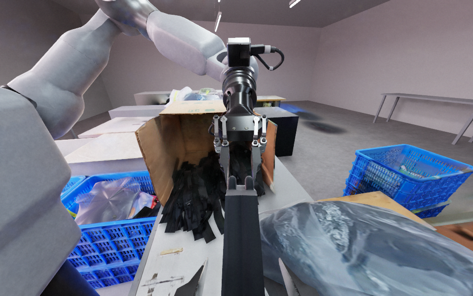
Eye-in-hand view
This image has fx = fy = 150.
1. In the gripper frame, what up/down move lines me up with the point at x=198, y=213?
Down by 13.9 cm
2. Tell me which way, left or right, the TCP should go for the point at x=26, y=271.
Left
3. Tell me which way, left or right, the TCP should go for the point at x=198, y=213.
Left
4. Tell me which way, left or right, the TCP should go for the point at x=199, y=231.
Left
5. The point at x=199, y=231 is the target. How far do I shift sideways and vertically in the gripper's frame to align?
Left by 12.1 cm / down by 17.1 cm
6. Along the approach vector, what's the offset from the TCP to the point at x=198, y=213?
38.9 cm
